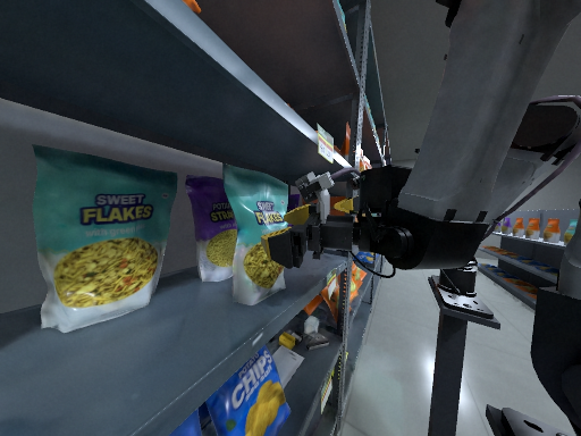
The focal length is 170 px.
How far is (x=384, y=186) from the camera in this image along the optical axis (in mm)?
231

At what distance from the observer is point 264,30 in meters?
0.525

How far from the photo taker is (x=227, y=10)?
0.478m

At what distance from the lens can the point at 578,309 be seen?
0.085m

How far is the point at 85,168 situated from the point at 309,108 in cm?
88.8

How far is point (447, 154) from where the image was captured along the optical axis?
0.152 meters

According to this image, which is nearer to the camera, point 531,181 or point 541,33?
point 541,33

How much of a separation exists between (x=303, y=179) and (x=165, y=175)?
13.13 inches

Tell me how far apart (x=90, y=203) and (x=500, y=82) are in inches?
20.68

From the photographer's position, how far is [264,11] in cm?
47.6

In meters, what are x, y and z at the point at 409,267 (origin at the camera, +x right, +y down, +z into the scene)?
(0.121, 0.050, 0.173)

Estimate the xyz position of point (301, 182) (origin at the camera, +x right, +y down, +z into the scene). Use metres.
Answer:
(0.017, -0.056, 0.264)

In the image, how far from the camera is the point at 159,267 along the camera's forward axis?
1.259ft

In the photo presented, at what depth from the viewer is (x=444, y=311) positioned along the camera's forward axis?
0.348 meters

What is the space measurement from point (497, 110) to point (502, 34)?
0.050 metres

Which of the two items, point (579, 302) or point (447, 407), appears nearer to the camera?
point (579, 302)

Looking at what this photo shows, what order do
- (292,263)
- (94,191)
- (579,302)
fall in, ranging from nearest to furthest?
1. (579,302)
2. (292,263)
3. (94,191)
